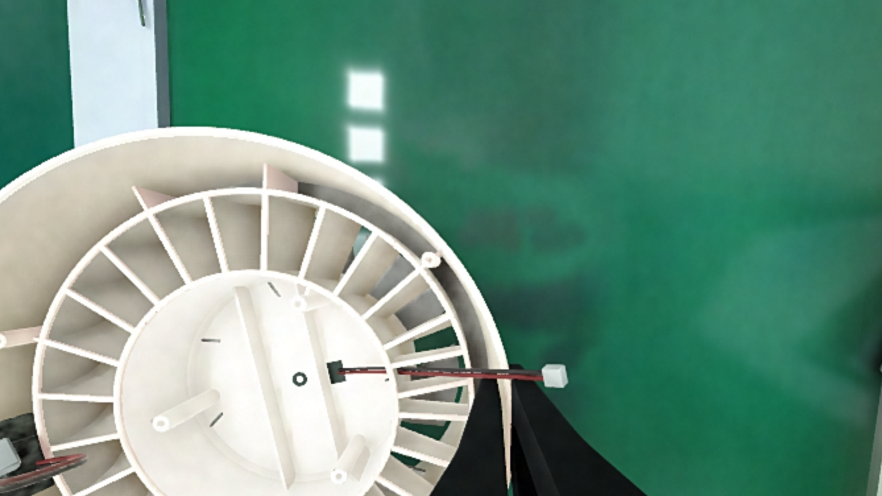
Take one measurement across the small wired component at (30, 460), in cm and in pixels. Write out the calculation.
Actual span ≈ 2.2 cm
Opposite edges: (16, 417), (40, 491)
Apparent span = √((40 - 16)² + (491 - 417)²) = 78 px
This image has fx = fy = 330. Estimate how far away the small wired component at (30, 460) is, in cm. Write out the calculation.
Depth = focal length × actual span / apparent span = 330 × 2.2 / 78 = 9.3 cm
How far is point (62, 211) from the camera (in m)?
0.083
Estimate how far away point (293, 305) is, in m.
0.096
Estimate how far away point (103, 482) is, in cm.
9.5
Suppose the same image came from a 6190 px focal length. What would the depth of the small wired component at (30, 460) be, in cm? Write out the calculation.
Depth = focal length × actual span / apparent span = 6190 × 2.2 / 78 = 174.6 cm
